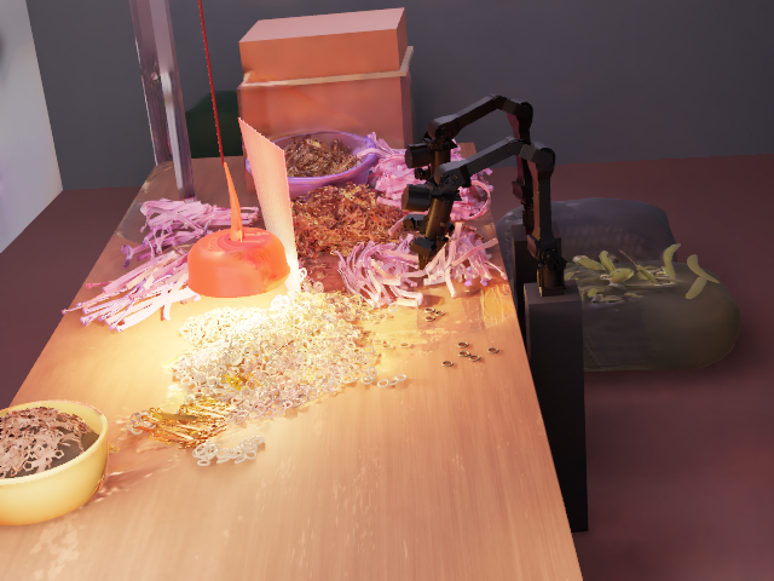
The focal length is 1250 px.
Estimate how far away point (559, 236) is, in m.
3.720
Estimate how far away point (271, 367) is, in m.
3.034
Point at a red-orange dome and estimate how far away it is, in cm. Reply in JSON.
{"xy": [229, 266], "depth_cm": 305.8}
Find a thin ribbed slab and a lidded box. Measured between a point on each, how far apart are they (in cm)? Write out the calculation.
Thin ribbed slab: at (266, 155), depth ≈ 329.6 cm
Lidded box: at (323, 51), depth ≈ 414.3 cm
Offset across the image ≈ 45.0 cm
Depth offset = 414.3 − 329.6 = 84.7 cm
Total distance = √(offset across the image² + depth offset²) = √(45.0² + 84.7²) = 95.9 cm
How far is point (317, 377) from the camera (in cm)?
299.6
